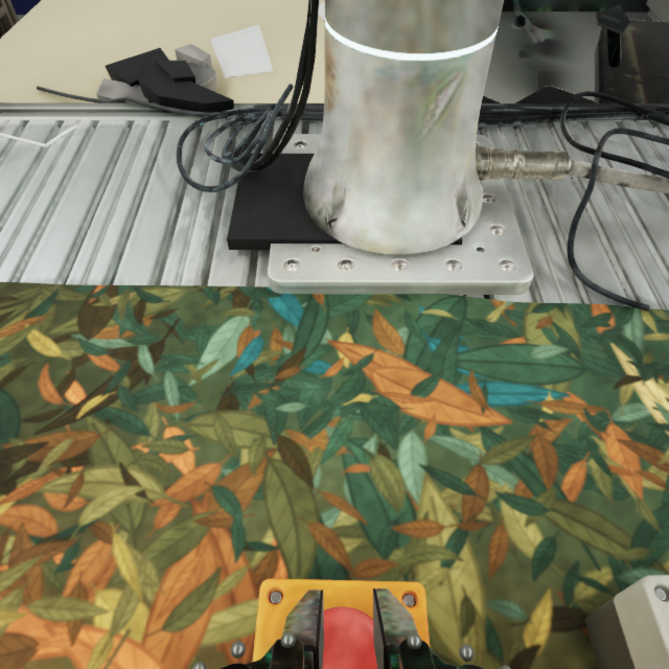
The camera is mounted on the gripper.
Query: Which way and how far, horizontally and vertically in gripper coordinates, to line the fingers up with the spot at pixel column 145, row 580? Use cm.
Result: To center the spot at pixel column 145, row 580 on the tool axis, the gripper moves 11.3 centimetres left and 4.5 centimetres down.
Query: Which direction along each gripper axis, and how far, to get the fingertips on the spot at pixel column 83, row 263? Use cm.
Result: It's 22.4 centimetres left, 15.4 centimetres up and 29.2 centimetres forward.
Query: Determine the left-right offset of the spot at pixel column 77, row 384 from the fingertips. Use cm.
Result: 19.2 centimetres left or so.
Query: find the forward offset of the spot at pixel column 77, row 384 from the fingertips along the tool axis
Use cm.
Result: 21.0 centimetres from the fingertips.
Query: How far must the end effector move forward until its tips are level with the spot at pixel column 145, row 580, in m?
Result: Roughly 0.123 metres ahead of the tips.
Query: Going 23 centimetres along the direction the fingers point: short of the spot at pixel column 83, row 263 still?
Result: yes
